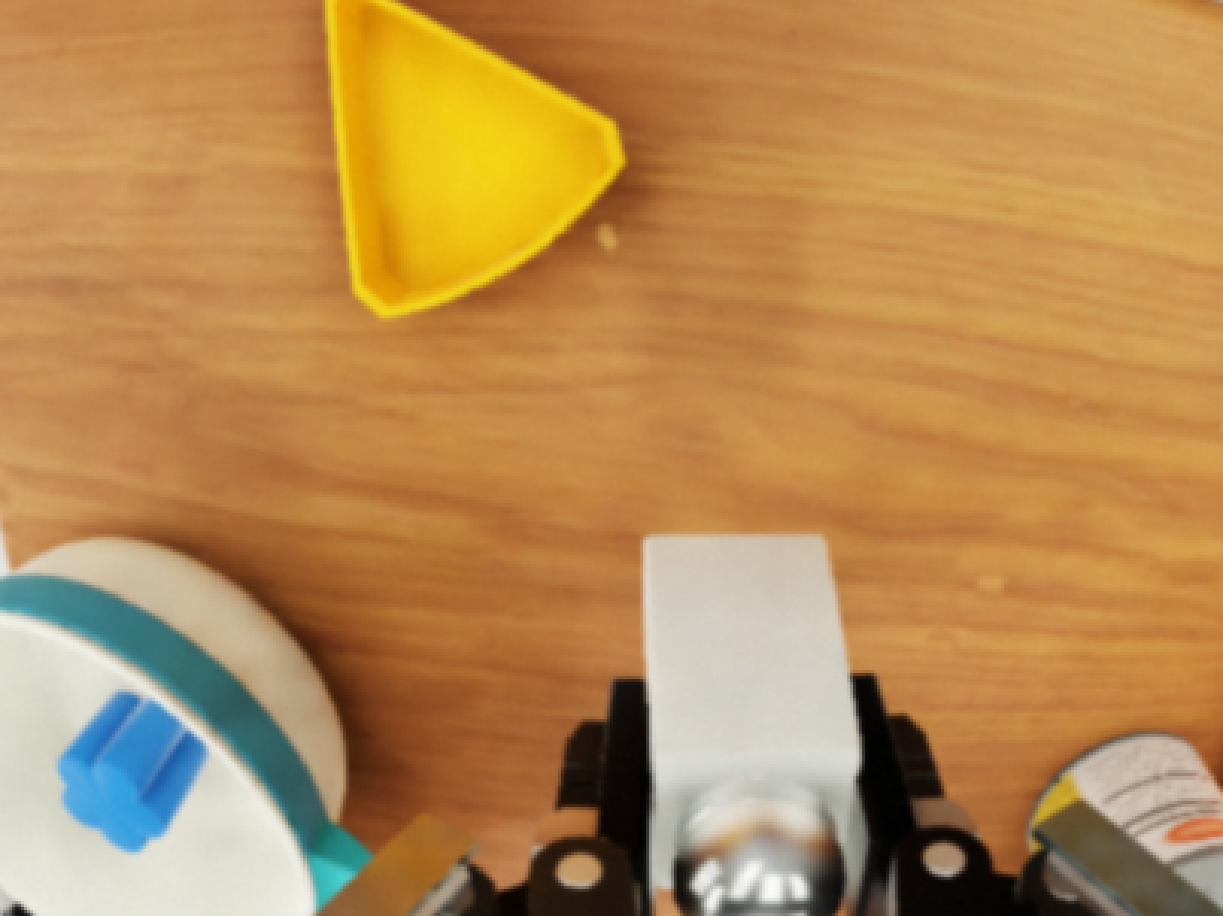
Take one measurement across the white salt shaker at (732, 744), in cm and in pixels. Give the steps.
Physical size ≈ 2.9 cm
Edges: (650, 748), (858, 739)
Apparent size = √((858 - 650)² + (748 - 739)²) = 208 px
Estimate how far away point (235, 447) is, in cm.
21.2
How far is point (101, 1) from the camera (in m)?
0.170
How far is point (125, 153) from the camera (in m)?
0.184
